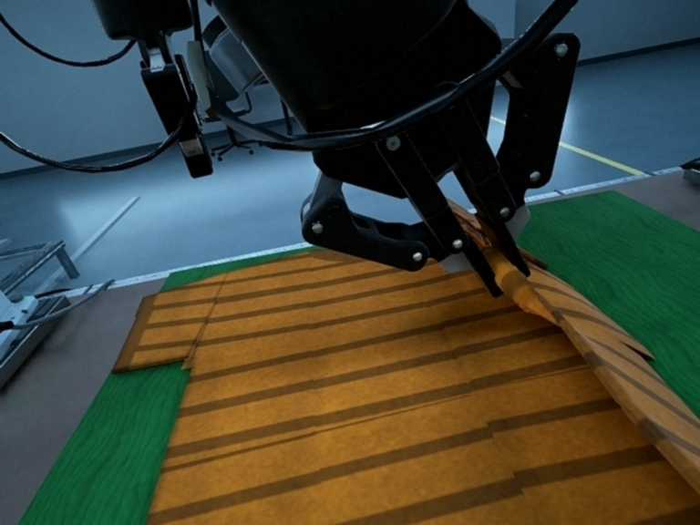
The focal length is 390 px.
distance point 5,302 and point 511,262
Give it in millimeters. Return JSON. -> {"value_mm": 581}
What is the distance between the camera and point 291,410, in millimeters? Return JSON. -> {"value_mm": 216}
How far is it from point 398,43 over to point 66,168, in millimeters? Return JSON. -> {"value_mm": 323}
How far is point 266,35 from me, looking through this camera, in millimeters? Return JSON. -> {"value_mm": 121}
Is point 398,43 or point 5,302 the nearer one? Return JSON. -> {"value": "point 398,43"}
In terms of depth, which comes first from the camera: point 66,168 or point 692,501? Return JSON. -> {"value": "point 692,501"}
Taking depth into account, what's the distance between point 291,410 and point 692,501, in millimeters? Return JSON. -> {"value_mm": 176}
